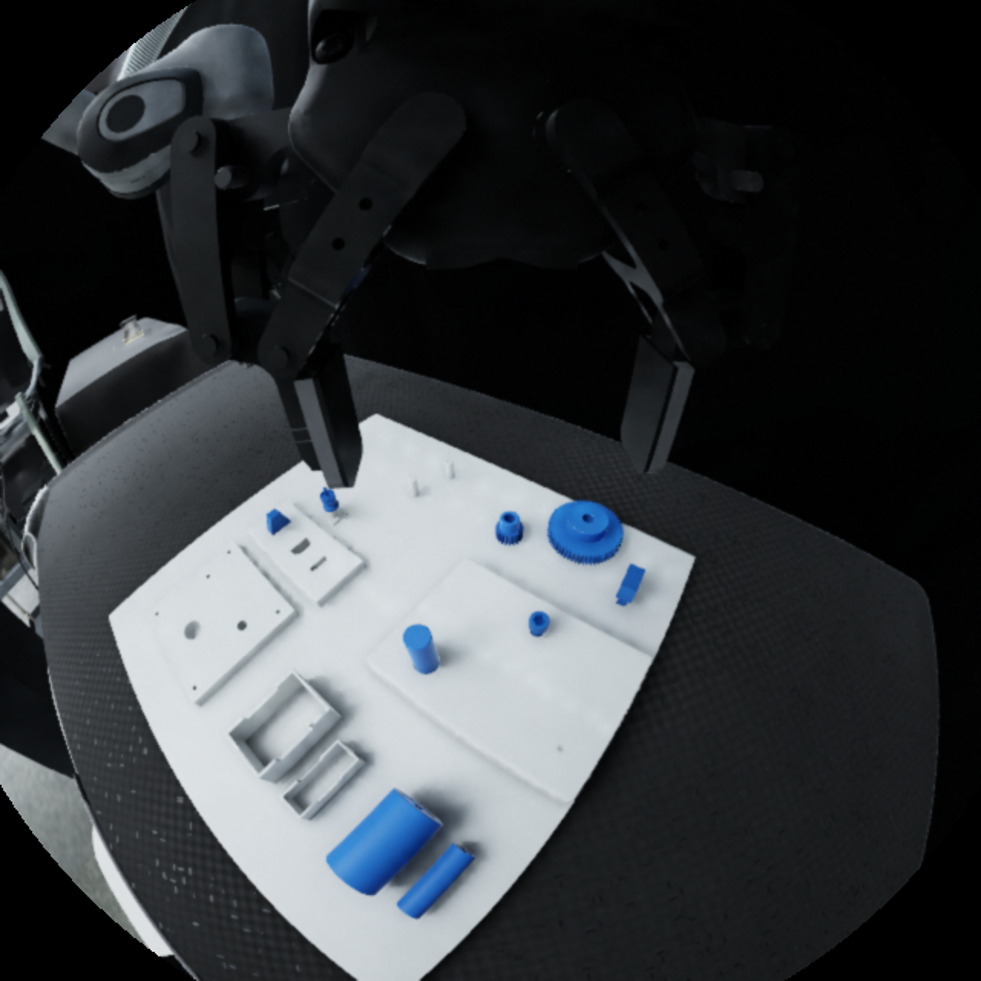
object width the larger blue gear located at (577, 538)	60 millimeters
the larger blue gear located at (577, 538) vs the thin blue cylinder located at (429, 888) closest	the thin blue cylinder
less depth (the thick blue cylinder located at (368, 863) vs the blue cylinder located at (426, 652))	the thick blue cylinder
